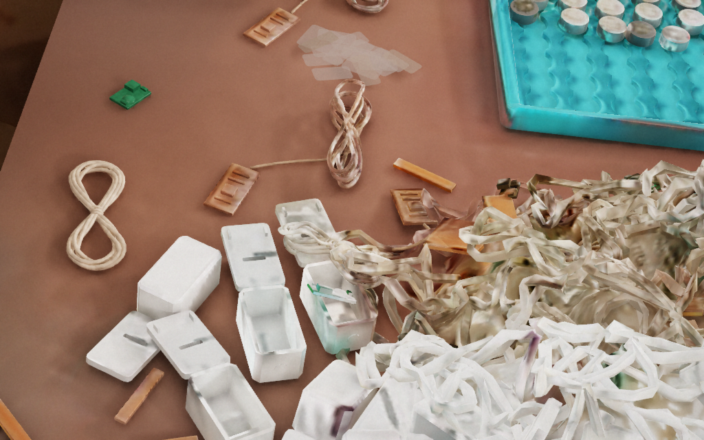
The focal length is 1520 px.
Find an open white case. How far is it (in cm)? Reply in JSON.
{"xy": [249, 249], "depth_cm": 46.1}
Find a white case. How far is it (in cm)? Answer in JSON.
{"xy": [170, 291], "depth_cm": 44.5}
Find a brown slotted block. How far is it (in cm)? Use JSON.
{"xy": [405, 208], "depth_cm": 49.6}
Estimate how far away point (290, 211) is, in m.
0.475
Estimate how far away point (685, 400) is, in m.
0.383
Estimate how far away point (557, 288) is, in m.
0.407
